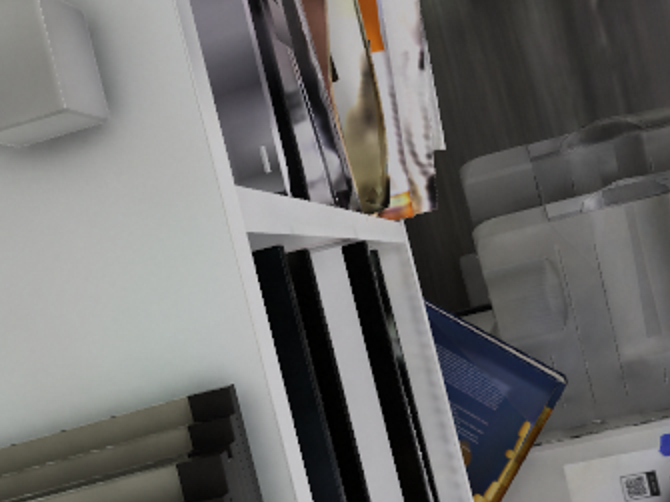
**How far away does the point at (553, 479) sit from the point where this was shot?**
1.026 meters

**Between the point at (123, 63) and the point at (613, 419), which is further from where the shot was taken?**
the point at (613, 419)

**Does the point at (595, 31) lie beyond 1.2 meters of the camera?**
yes

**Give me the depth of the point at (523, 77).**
2.003 meters

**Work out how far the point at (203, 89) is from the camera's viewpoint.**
0.273 meters

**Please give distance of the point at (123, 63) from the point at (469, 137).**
1.802 meters

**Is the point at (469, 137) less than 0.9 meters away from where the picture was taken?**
no

